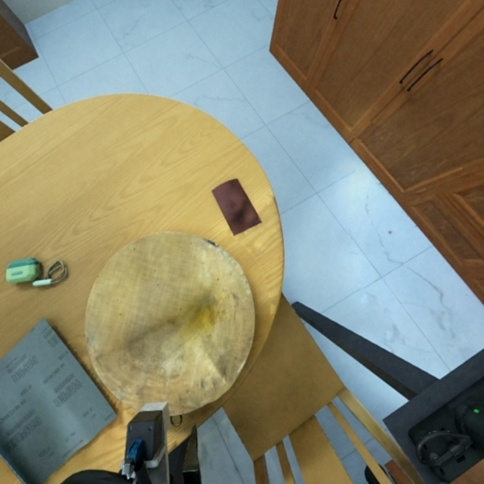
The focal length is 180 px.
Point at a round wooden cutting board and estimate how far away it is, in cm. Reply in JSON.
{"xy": [162, 306], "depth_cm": 32.8}
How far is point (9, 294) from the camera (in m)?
0.395
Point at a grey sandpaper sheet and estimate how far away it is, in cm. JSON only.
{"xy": [29, 388], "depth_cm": 35.4}
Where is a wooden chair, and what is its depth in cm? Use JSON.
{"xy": [264, 416], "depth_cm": 60.2}
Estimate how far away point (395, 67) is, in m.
0.835
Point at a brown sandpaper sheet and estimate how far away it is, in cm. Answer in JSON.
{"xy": [235, 213], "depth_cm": 39.6}
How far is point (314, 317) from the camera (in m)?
0.783
